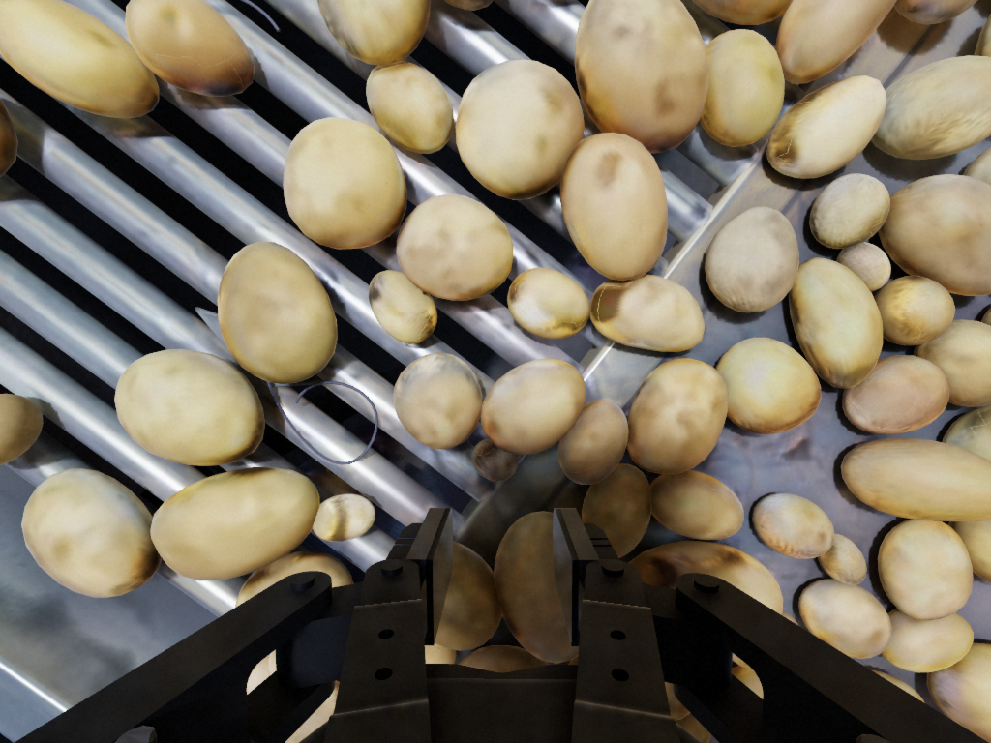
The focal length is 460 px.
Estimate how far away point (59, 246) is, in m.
0.209
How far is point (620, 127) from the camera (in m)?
0.179
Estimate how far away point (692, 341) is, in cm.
19.2
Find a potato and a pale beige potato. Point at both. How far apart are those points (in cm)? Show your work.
Potato: at (476, 255), depth ≈ 17.5 cm
Pale beige potato: at (842, 618), depth ≈ 20.0 cm
Offset across the image ≈ 21.7 cm
Depth offset = 20.0 - 17.5 = 2.5 cm
Straight-line distance = √(offset across the image² + depth offset²) = √(21.7² + 2.5²) = 21.8 cm
